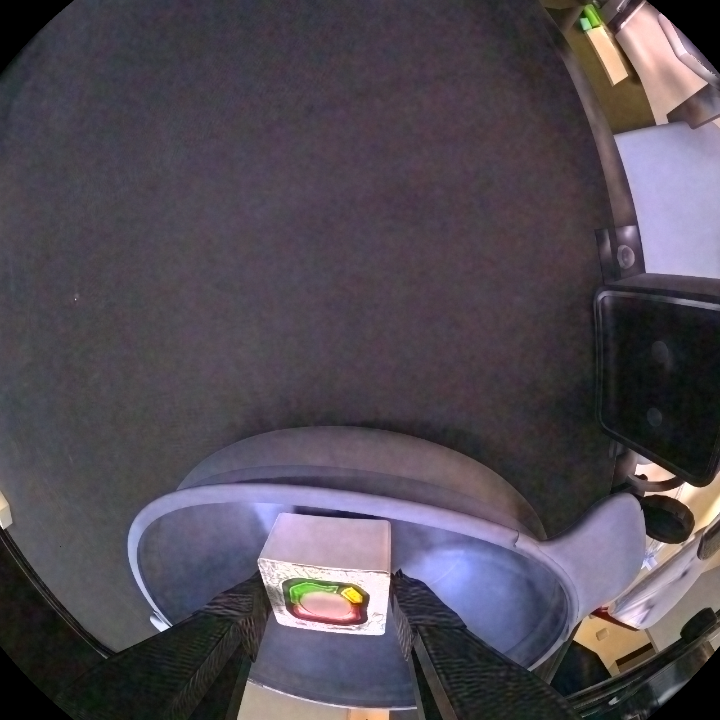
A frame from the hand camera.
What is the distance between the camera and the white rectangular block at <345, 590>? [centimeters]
7.3 cm
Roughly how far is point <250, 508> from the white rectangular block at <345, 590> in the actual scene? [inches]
1.9 in
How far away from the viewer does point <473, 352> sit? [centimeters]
8.4 cm
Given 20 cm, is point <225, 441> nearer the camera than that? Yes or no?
yes
